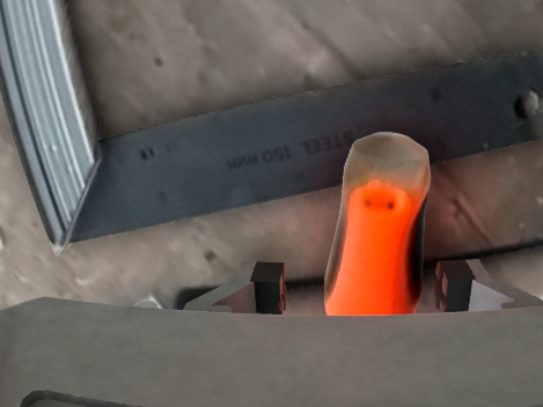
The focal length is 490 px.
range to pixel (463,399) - 8.4 centimetres
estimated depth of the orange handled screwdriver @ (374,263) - 14.3 centimetres
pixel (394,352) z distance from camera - 10.0 centimetres
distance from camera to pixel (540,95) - 14.7 centimetres
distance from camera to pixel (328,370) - 9.7 centimetres
